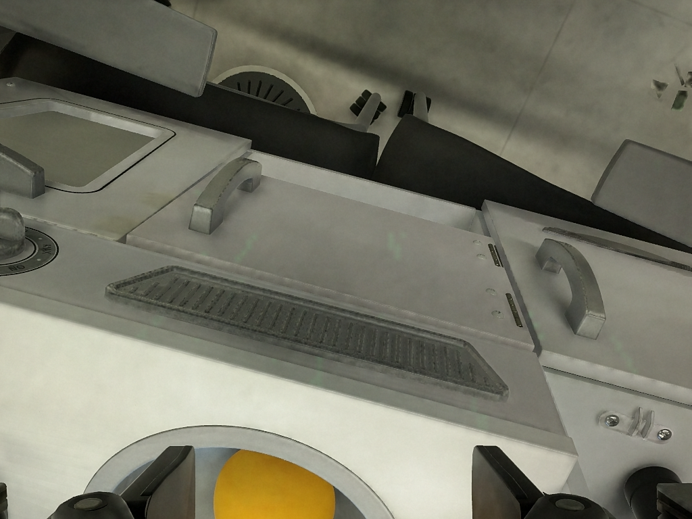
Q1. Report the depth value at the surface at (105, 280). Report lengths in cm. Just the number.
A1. 28.3

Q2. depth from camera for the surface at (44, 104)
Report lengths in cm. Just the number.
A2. 53.6

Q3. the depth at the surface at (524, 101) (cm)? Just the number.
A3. 101.9

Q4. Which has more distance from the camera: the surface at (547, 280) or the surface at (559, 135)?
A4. surface at (559, 135)

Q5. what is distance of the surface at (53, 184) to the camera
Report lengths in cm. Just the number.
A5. 37.1

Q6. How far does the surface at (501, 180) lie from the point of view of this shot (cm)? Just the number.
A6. 62.5

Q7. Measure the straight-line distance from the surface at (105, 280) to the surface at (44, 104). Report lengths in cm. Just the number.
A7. 33.8

